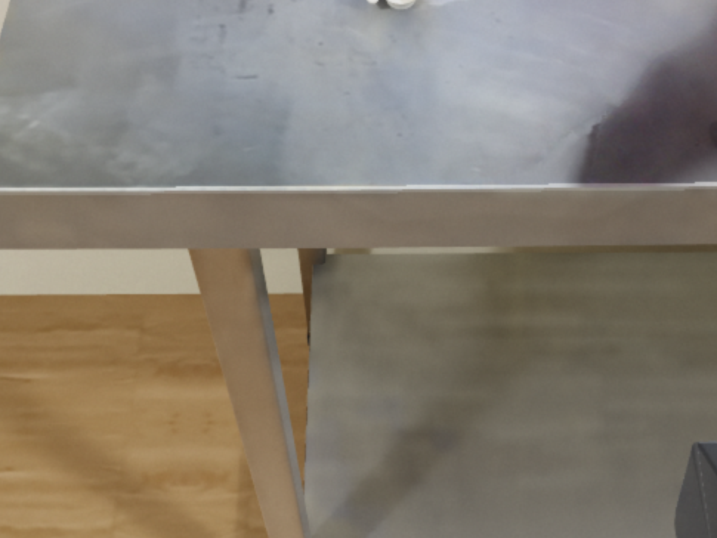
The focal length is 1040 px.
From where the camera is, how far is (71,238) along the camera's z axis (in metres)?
0.426

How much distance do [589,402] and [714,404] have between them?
0.451 ft

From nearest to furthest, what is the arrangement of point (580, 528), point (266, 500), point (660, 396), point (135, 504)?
point (266, 500) → point (580, 528) → point (660, 396) → point (135, 504)

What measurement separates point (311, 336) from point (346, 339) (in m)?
0.041

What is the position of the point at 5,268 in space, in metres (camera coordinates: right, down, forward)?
(-0.475, -0.001, 1.405)

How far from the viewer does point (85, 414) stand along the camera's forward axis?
135.6cm

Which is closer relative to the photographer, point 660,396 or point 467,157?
point 467,157

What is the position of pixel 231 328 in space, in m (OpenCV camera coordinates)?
(-0.072, 0.034, 0.593)

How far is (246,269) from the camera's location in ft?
1.780

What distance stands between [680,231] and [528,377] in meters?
0.742

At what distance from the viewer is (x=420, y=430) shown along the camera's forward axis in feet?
3.656

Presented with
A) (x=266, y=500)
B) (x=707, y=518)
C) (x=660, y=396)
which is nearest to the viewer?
(x=707, y=518)

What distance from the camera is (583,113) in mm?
417

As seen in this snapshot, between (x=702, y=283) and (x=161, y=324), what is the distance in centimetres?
71.3

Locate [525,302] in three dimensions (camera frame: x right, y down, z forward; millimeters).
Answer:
(195, 39, 1201)

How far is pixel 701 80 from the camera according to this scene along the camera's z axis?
42.5 centimetres

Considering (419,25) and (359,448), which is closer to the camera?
(419,25)

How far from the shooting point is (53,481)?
130.6 cm

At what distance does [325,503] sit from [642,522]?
32.5cm

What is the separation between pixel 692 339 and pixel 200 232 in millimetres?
874

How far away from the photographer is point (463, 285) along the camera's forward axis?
3.988ft

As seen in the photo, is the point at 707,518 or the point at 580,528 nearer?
the point at 707,518

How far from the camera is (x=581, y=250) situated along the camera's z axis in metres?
1.358
